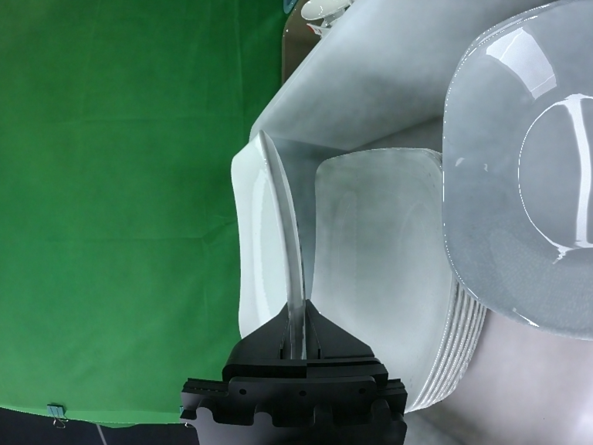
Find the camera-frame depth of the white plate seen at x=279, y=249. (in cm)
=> 22.4 cm
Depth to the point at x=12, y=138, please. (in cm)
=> 31.0 cm
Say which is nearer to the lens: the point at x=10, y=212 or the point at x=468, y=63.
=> The point at x=468, y=63
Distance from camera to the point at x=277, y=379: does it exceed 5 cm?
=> Yep
